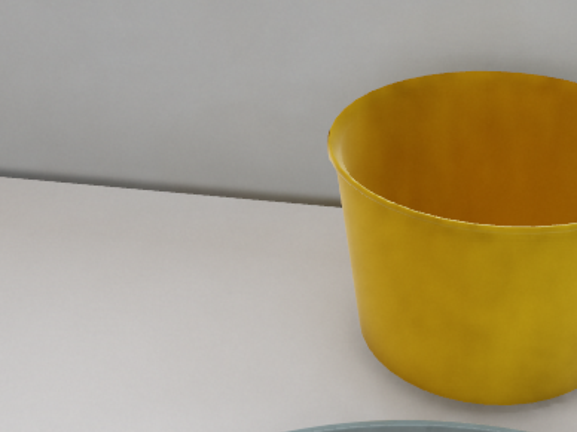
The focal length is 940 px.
Nearer to camera: the spot at <553, 193>, or the spot at <433, 229>?
spot at <433, 229>
what depth is the yellow tub at <467, 247> at
(in centimetres)
33.2
Which sits in front relative to the camera, the spot at <573, 132> or the spot at <518, 330>?
spot at <518, 330>
What is the true 3D distance from the spot at <475, 346> to the yellow tub at <467, 247> (centimetres)?
4.9
How far is the spot at <573, 132> away from the spot at <433, 229> (centimetres)?
13.1
